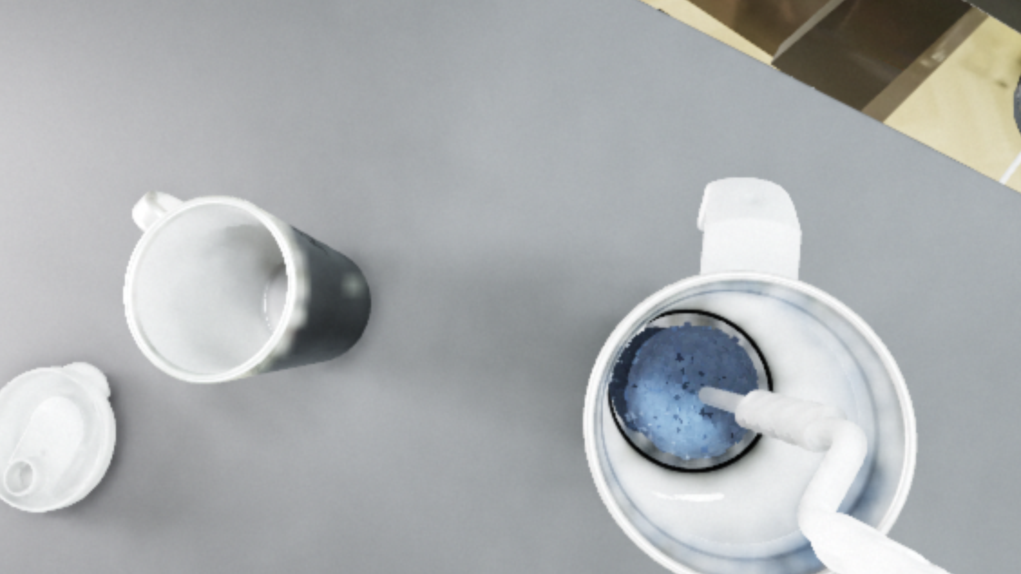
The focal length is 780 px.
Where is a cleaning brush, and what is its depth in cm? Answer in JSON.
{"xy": [699, 393], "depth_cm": 33.7}
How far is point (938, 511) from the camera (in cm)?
39.5
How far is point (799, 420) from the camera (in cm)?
23.9
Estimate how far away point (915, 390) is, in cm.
40.4
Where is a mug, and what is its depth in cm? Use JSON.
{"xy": [279, 287], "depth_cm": 47.1}
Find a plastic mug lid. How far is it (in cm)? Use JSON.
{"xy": [44, 469], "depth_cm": 47.9}
